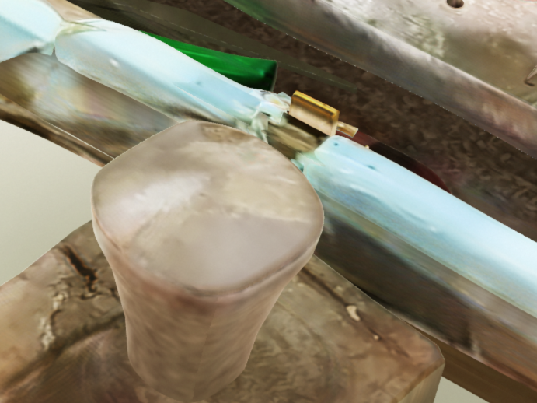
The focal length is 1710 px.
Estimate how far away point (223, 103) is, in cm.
70.7
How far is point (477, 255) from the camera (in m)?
0.670
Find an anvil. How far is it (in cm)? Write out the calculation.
Pixel: (217, 200)
Edges: (127, 342), (252, 134)
Apparent size = sqrt((252 - 127)**2 + (342 - 134)**2) = 243 px
True size ~ 9.0 cm
Distance = focal length * true size / apparent size = 1710 * 9.0 / 243 = 63.3 cm
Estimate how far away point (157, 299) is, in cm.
57.6
